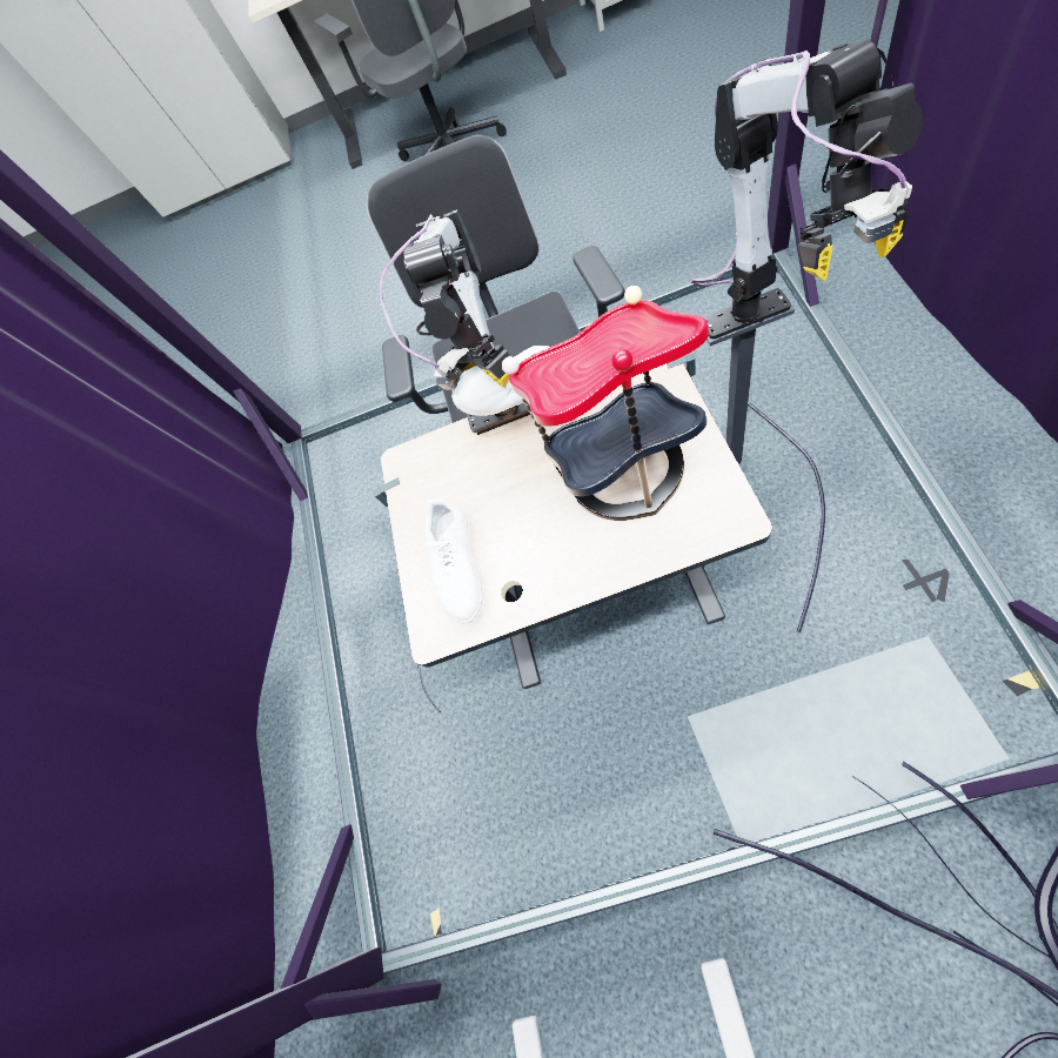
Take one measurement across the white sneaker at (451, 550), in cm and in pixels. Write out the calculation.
True size ~ 27.9 cm
Edges: (440, 498), (467, 624)
Size in pixels = sqrt((467 - 440)**2 + (624 - 498)**2) = 129 px
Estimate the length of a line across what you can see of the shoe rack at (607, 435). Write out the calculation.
True size ~ 37.2 cm
Edges: (590, 324), (680, 481)
Size in pixels = sqrt((680 - 590)**2 + (481 - 324)**2) = 181 px
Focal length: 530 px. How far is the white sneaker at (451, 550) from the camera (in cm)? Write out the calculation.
Depth = focal length * true size / size in pixels = 530 * 27.9 / 129 = 114.6 cm
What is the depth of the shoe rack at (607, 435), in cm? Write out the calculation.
Depth = focal length * true size / size in pixels = 530 * 37.2 / 181 = 108.9 cm
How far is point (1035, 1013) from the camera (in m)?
1.130
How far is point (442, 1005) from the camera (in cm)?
136.9
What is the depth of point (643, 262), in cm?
230.1
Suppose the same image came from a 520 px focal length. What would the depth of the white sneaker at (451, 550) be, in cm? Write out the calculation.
Depth = focal length * true size / size in pixels = 520 * 27.9 / 129 = 112.5 cm
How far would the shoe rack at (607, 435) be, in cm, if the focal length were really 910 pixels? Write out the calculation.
Depth = focal length * true size / size in pixels = 910 * 37.2 / 181 = 187.0 cm
